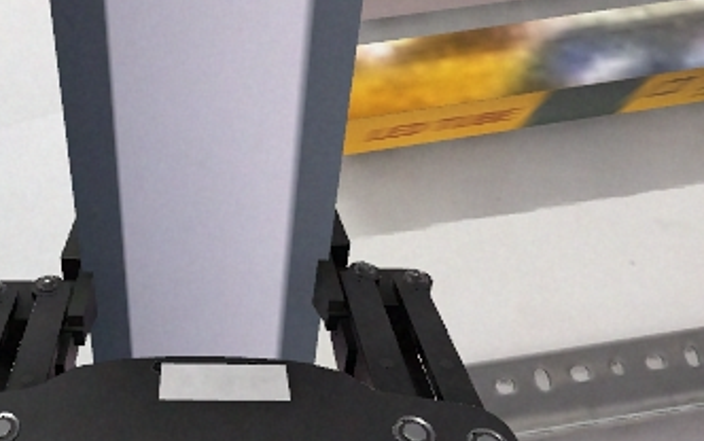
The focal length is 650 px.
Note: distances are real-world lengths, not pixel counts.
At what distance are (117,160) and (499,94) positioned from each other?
0.268 meters

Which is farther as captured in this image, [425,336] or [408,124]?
[408,124]

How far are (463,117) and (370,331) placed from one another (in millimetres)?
260

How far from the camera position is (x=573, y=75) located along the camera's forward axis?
365 mm

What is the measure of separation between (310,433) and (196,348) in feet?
0.193

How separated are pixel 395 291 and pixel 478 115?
249mm

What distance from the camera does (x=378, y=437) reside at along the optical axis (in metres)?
0.100

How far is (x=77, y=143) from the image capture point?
0.112 m

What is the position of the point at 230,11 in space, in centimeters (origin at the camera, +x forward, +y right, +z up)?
(10.4, -2.0, 3.5)

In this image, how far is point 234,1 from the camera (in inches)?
4.06

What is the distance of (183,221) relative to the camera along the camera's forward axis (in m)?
0.127

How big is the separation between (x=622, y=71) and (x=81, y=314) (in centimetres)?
32.8

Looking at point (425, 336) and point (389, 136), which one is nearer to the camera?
point (425, 336)

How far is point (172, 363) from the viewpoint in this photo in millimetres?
104

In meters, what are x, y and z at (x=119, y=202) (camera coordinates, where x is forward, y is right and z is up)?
(0.122, -0.046, 0.003)

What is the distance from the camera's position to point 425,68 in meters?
0.348

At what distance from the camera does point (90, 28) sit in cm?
10.0

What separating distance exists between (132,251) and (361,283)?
47 millimetres

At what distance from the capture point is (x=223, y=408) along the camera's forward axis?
0.099 meters

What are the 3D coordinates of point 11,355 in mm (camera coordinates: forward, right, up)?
(125, -70, -28)
